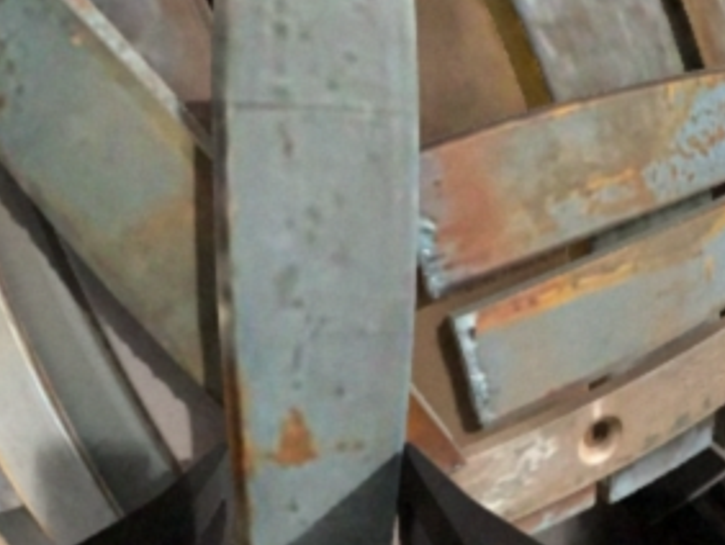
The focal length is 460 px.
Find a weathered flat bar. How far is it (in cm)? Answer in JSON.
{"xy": [330, 116], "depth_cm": 8.6}
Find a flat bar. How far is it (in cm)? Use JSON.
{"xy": [50, 448], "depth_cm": 14.7}
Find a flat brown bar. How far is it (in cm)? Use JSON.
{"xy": [708, 374], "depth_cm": 13.8}
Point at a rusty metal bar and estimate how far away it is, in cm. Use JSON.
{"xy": [479, 230], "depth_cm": 12.2}
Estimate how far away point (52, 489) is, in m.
0.153
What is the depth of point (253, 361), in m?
0.101
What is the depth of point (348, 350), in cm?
10.0
